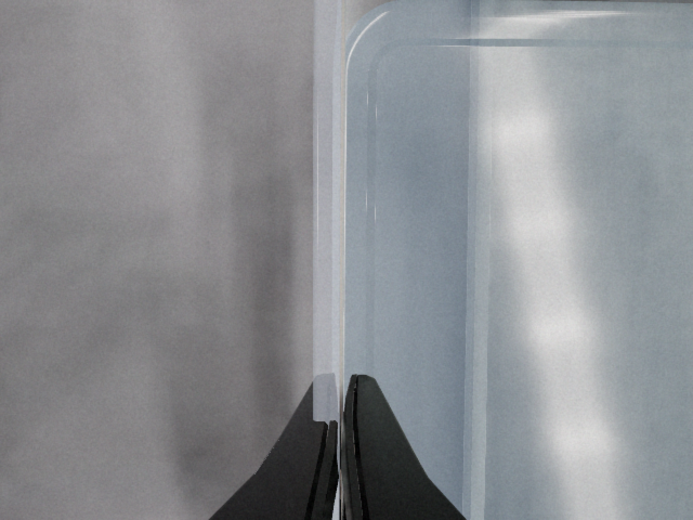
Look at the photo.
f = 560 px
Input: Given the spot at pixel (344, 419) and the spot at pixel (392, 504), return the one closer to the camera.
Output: Looks like the spot at pixel (392, 504).
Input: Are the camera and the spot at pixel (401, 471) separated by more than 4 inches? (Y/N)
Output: N
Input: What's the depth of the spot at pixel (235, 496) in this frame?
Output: Around 2.4 inches.
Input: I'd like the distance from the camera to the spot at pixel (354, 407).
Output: 3.4 inches or so.
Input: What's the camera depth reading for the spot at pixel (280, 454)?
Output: Estimated at 2.8 inches.
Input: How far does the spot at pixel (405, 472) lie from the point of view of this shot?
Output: Maybe 2.6 inches.
